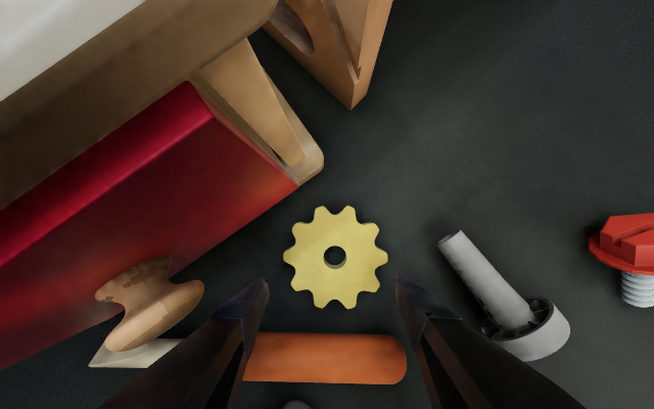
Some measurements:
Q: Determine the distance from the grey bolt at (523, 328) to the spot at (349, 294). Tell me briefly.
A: Looks like 7.7 cm.
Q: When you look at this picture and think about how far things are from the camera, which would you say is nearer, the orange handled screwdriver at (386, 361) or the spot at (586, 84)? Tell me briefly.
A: The orange handled screwdriver at (386, 361) is the nearer one.
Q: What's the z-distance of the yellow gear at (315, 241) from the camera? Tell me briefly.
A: 12.0 cm from the camera.
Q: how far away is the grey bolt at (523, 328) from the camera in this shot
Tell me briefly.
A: Maybe 10.2 cm.
